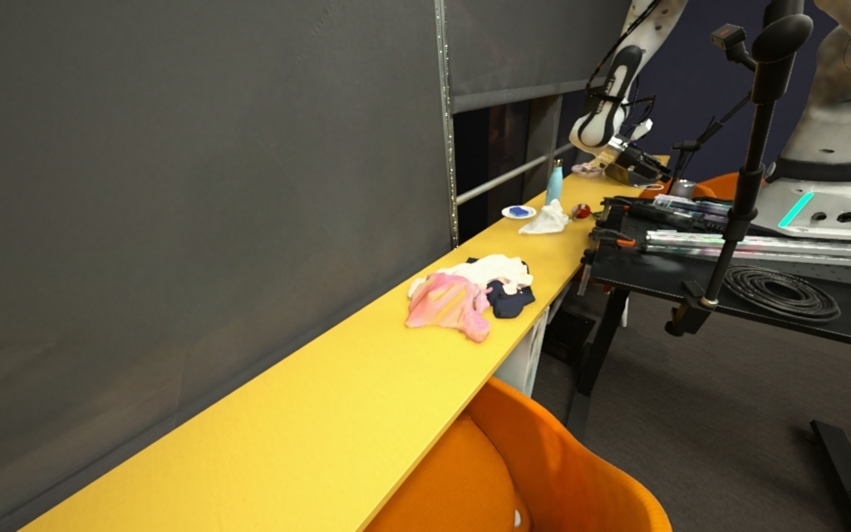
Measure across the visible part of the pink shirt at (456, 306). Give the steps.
True size ≈ 23.6 cm
Edge pixels: (411, 296), (482, 312)
Size in the image = √((482 − 411)² + (312 − 296)²) = 73 px
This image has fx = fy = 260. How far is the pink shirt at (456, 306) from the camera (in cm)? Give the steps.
Depth = focal length × true size ÷ size in the image = 260 × 23.6 ÷ 73 = 84.1 cm
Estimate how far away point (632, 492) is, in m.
0.412
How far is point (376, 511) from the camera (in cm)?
44.9
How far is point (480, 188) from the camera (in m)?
1.293
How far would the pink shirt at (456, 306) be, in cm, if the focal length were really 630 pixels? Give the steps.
Depth = focal length × true size ÷ size in the image = 630 × 23.6 ÷ 73 = 203.7 cm
